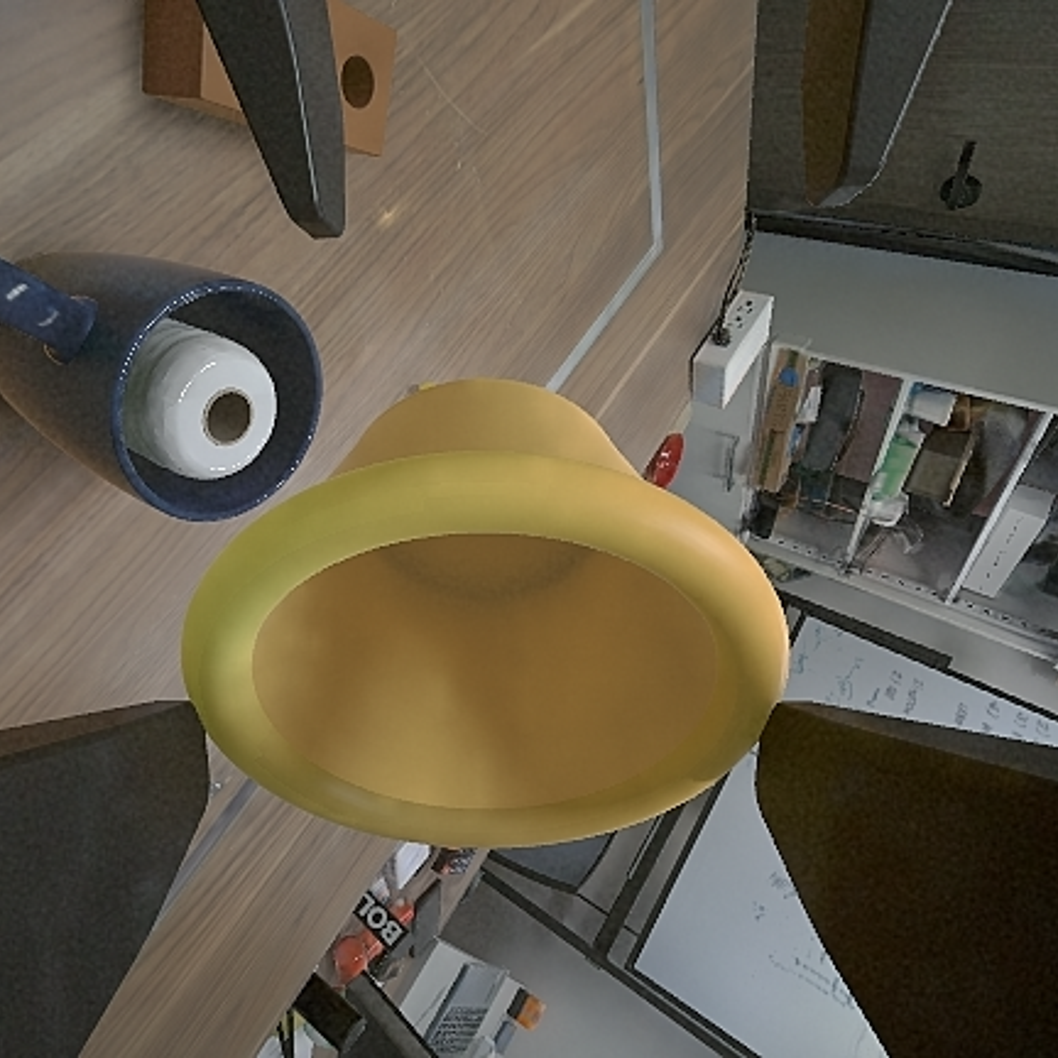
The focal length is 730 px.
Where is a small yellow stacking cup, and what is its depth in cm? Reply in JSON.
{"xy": [373, 672], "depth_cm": 8.7}
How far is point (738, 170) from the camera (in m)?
0.809
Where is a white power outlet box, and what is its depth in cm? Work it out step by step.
Location: (738, 353)
Endpoints: (695, 401), (763, 293)
Apparent size = √((763 - 695)² + (401 - 293)²) = 128 px
Physical size ≈ 15.6 cm
Distance from the camera = focal length × physical size / apparent size = 730 × 15.6 / 128 = 89.0 cm
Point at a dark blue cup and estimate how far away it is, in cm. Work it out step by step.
Location: (60, 378)
Endpoints: (84, 467), (144, 257)
Apparent size = √((144 - 84)² + (467 - 257)²) = 218 px
Physical size ≈ 7.2 cm
Distance from the camera = focal length × physical size / apparent size = 730 × 7.2 / 218 = 24.1 cm
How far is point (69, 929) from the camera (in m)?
0.047
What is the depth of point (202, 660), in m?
0.061
